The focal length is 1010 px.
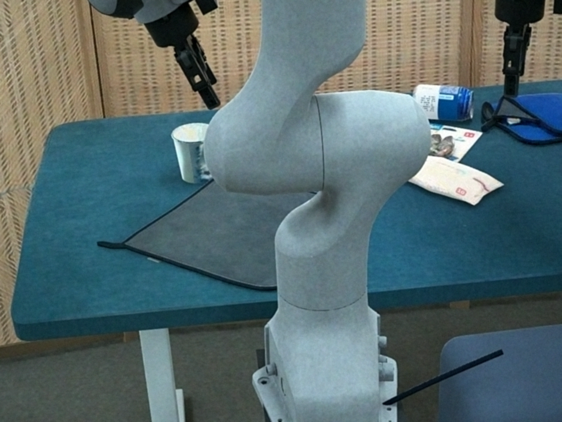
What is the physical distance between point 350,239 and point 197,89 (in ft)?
1.528

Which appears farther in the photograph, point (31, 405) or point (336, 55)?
point (31, 405)

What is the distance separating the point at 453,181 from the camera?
1.716 metres

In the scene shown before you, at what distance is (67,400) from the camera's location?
7.836 ft

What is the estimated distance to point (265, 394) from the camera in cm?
127.1

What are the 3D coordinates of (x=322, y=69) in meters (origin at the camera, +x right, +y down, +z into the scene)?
(0.043, -0.146, 1.045)

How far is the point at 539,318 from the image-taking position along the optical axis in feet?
8.487

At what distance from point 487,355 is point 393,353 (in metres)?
1.280

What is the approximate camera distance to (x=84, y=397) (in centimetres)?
239.6

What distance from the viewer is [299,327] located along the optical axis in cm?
121.2

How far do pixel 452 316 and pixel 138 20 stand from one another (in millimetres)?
1397

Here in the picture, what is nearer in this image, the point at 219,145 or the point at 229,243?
the point at 219,145

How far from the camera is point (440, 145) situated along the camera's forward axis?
6.087 feet

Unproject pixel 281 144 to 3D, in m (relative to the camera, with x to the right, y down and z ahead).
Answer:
(0.000, -0.071, 1.087)

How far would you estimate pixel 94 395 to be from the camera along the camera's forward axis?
7.879 ft

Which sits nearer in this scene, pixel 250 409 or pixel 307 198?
pixel 307 198

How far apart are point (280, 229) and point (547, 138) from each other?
2.823ft
